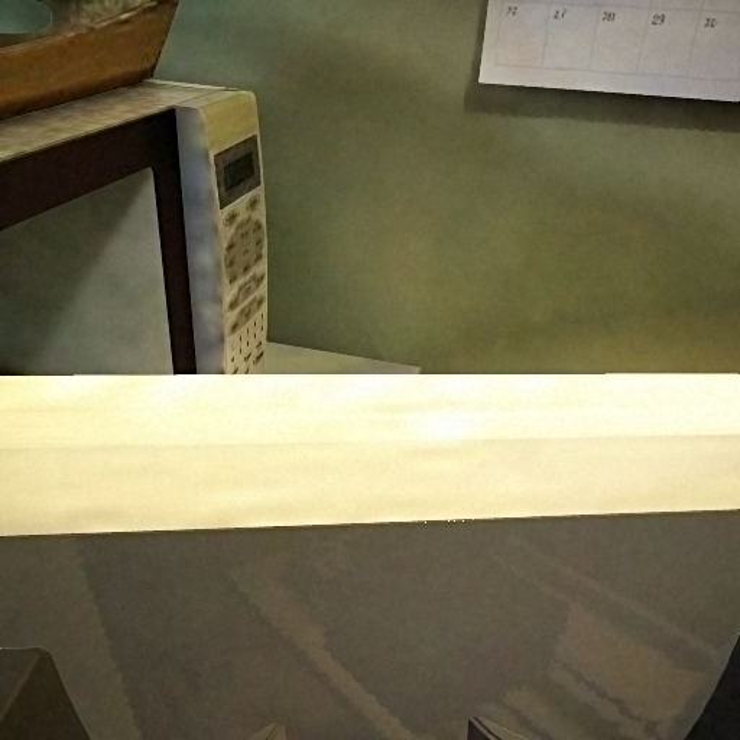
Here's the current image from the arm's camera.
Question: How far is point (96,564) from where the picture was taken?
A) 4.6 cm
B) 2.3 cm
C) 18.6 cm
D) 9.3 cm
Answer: C

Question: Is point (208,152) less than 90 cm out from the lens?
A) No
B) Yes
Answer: B

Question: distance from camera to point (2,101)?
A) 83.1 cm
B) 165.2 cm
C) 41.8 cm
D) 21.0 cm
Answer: C

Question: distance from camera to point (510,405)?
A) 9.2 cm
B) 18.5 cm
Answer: B

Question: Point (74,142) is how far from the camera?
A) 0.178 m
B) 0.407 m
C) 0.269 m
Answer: B

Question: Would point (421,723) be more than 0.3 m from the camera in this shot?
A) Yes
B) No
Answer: B

